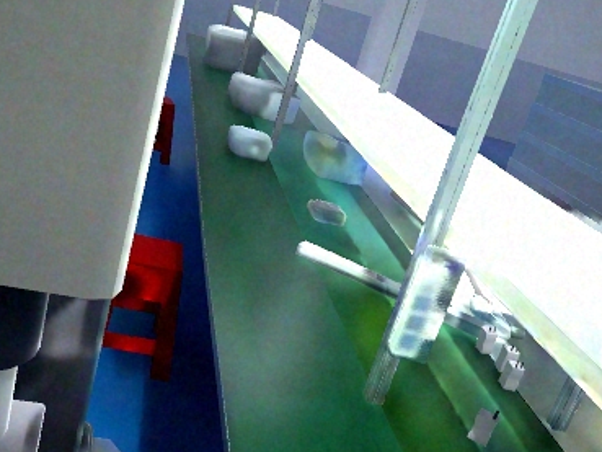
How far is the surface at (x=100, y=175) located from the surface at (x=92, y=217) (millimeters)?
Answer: 20 millimetres
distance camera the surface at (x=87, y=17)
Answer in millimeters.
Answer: 276 millimetres
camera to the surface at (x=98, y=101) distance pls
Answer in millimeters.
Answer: 288 millimetres
